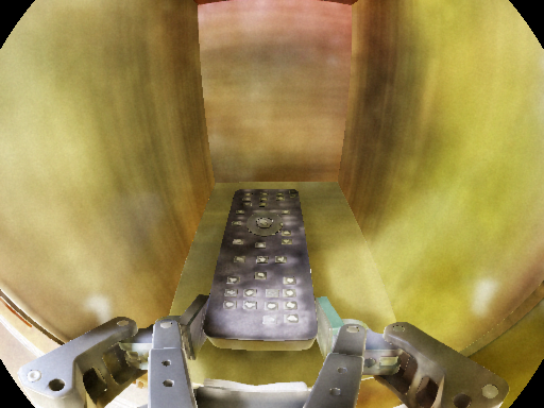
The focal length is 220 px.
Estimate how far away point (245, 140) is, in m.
0.247
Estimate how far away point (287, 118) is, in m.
0.232
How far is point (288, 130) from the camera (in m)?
0.240
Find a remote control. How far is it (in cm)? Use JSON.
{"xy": [258, 294], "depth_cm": 10.9}
